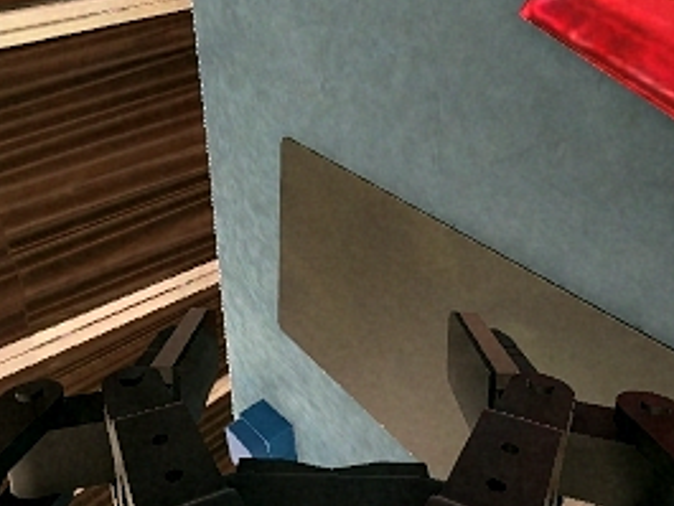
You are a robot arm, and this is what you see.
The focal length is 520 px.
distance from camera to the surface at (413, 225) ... 34.3cm
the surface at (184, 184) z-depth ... 90.9cm
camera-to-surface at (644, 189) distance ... 23.5cm
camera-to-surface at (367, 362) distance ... 44.6cm
